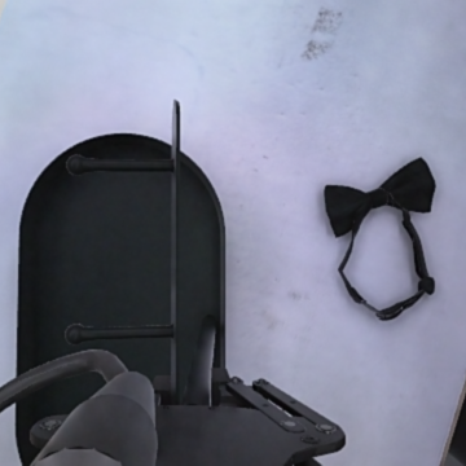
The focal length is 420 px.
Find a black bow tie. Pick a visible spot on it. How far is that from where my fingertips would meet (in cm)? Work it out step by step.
Where the fingertips would meet: pixel (190, 389), depth ~ 19.3 cm
Black bow tie: pixel (405, 189), depth ~ 37.2 cm
Ahead = object depth - fingertip depth = 37.2 - 19.3 = 17.9 cm
Right of the fingertips ~ 18.6 cm
Down from the fingertips ~ -10.9 cm
Distance = sqrt(ahead**2 + right**2 + down**2) = sqrt(17.9**2 + 18.6**2 + (-10.9)**2) = 28.0 cm
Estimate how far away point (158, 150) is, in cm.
35.4
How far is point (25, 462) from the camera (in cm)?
31.8
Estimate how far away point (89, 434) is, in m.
0.029
